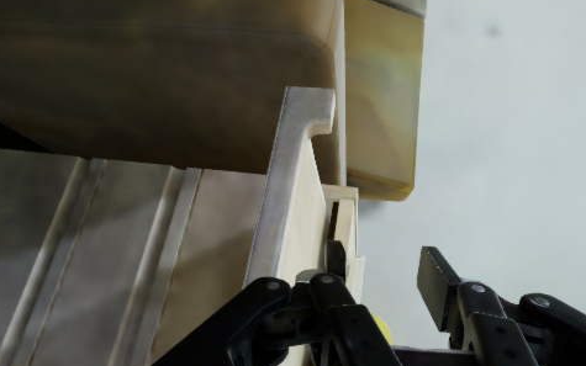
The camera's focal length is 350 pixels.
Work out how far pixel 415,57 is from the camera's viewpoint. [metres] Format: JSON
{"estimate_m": 1.036}
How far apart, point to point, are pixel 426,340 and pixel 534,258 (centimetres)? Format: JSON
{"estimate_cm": 42.5}
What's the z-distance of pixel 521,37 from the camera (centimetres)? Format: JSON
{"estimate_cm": 131.7}
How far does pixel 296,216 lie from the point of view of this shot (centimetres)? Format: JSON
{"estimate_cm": 26.3}
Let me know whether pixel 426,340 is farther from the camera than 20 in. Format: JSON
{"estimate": true}
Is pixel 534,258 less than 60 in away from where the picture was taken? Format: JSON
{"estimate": true}
